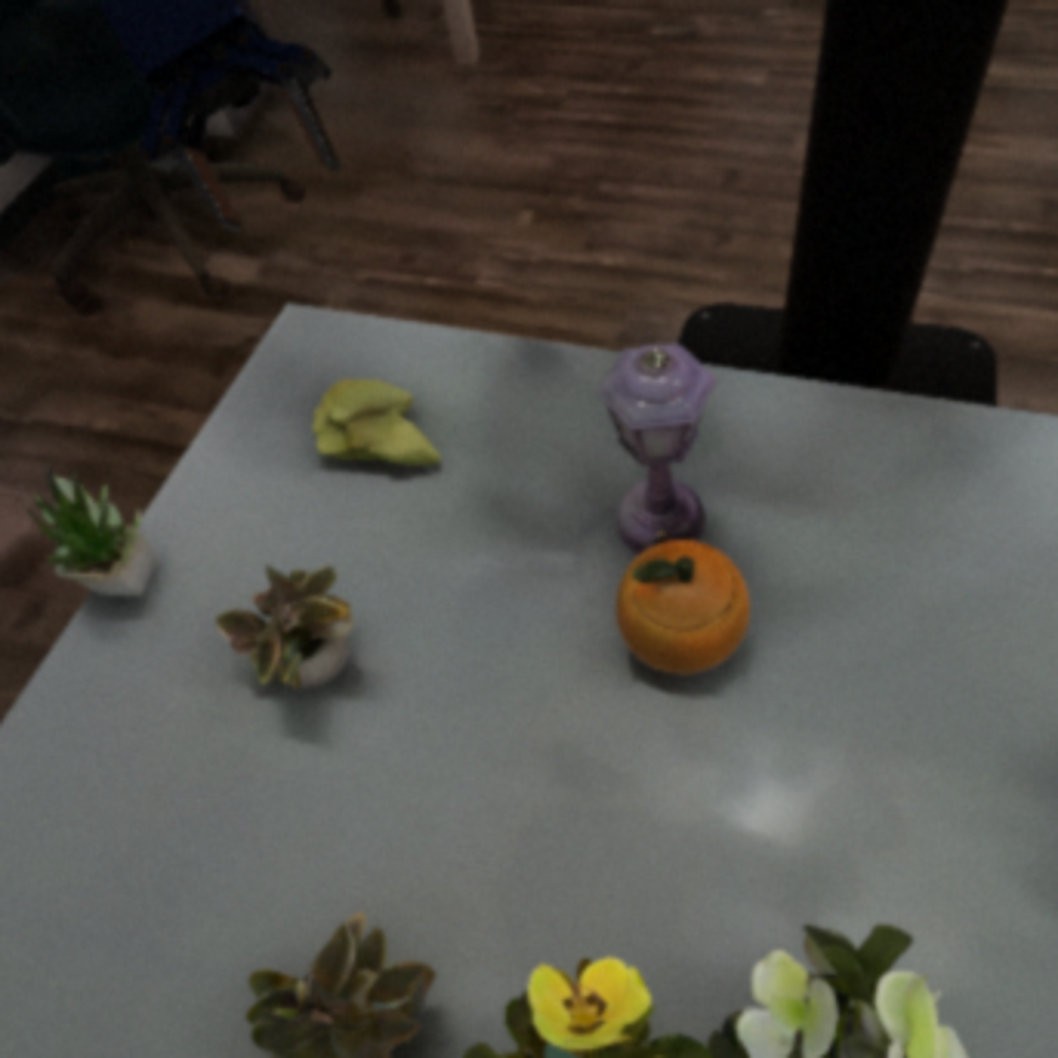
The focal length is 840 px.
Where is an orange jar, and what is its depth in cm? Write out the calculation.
Position in the image: (723, 633)
Edges: (613, 607), (748, 607)
Size in pixels = 748 - 613 = 135 px
Real size ≈ 9.7 cm
Distance = focal length · real size / size in pixels = 840 · 9.7 / 135 = 60.4 cm
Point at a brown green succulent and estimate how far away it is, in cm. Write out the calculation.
Position in the image: (300, 1019)
Edges: (271, 1055), (428, 965)
Size in pixels = √((428 - 271)² + (1055 - 965)²) = 181 px
Real size ≈ 9.6 cm
Distance = focal length · real size / size in pixels = 840 · 9.6 / 181 = 44.6 cm
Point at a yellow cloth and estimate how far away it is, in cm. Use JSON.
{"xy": [359, 433], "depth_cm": 75.3}
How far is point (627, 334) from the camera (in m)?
1.903
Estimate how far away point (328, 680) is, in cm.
64.6
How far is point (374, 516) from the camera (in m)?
0.734
